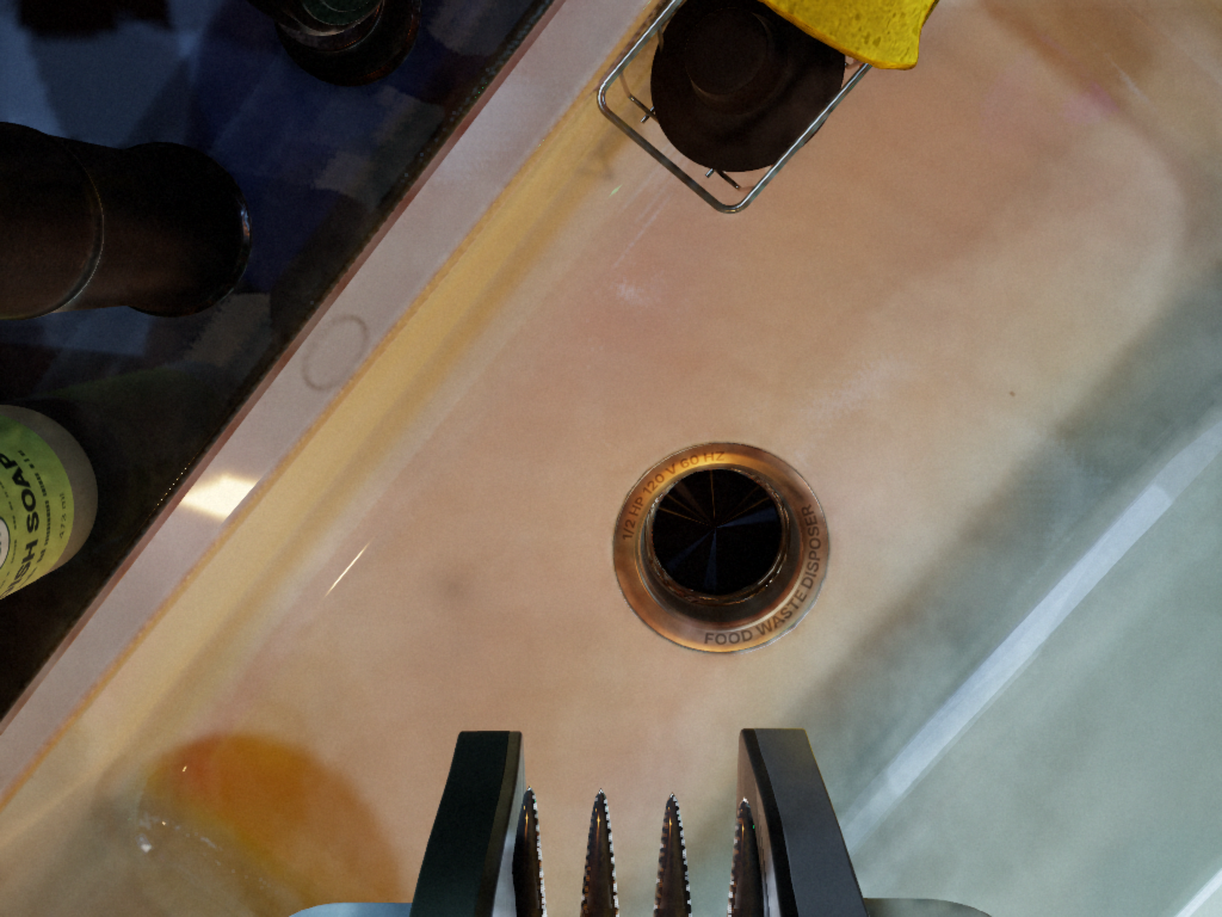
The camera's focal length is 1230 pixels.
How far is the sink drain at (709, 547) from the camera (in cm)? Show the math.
True size: about 11.4 cm
Edge pixels: (613, 547), (827, 547)
Apparent size = 827 - 613 = 214 px
Distance from the camera = focal length * true size / apparent size = 1230 * 11.4 / 214 = 65.5 cm
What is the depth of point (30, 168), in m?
0.278
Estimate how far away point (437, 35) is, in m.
0.398
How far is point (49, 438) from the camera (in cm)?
40.5
